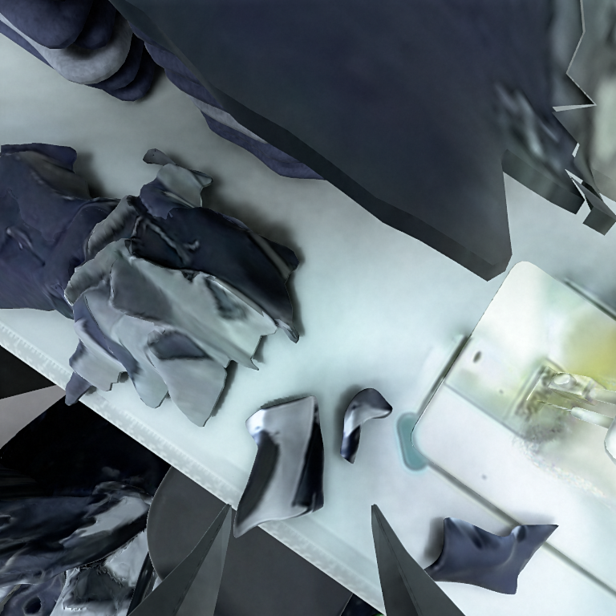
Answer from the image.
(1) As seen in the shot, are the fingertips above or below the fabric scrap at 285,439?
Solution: below
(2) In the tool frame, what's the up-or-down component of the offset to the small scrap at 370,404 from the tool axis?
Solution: 4.5 centimeters up
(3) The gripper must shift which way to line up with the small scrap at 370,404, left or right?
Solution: right
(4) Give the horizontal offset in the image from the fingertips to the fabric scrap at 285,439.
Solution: 1.3 centimeters left
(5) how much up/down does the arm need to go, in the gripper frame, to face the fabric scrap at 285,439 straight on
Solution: 1.8 centimeters up
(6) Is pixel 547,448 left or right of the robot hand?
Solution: right
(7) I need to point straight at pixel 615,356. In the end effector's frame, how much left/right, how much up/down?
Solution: 24.5 centimeters right / 7.4 centimeters up
